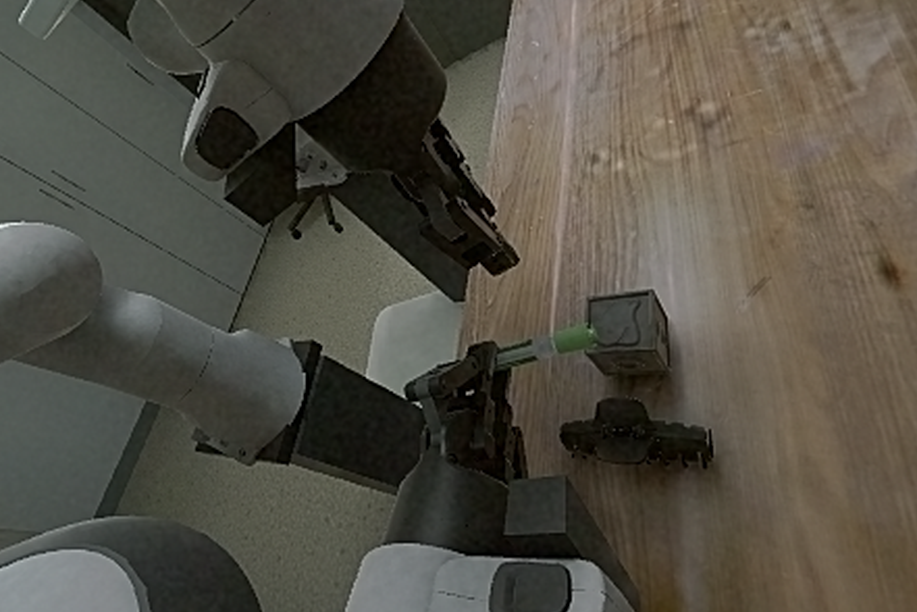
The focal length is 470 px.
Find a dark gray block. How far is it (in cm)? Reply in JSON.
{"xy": [637, 329], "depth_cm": 36.8}
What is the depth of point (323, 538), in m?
1.59
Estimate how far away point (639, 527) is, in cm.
35.1
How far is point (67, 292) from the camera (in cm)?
38.9
